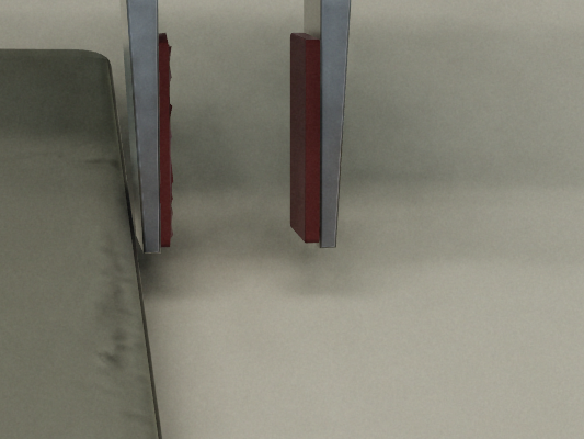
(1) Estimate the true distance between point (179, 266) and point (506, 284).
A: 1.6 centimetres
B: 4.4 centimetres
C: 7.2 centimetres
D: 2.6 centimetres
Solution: C
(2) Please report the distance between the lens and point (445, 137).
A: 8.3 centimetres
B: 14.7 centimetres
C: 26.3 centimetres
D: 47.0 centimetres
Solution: D
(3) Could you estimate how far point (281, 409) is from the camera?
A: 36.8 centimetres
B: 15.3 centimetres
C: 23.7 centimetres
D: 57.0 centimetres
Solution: A
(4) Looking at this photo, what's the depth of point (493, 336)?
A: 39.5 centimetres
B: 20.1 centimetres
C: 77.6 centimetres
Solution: A
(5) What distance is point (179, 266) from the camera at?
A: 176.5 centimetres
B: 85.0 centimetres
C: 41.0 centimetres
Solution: C
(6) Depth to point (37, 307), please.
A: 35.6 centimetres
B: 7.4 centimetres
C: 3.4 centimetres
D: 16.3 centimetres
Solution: A
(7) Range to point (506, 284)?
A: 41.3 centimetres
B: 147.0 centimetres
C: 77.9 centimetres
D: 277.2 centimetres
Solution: A
